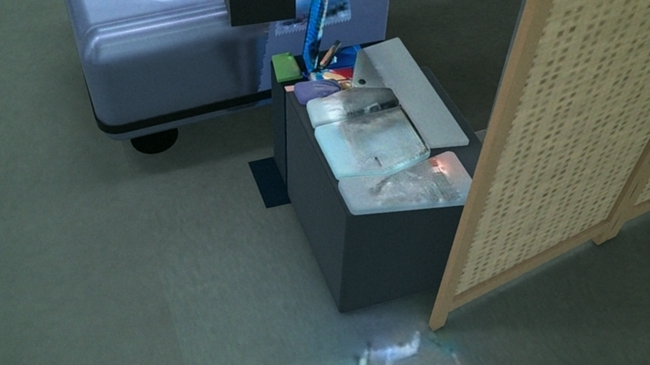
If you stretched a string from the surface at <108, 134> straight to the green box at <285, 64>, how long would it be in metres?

0.45 m

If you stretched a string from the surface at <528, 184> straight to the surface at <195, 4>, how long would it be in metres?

0.83 m

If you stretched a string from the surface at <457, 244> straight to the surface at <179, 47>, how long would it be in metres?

0.73 m

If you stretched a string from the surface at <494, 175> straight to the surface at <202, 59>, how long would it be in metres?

0.73 m

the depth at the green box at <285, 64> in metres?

1.53 m

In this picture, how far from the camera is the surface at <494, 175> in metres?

1.15 m

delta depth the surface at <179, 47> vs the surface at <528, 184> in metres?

0.25 m

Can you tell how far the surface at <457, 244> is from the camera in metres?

1.27 m

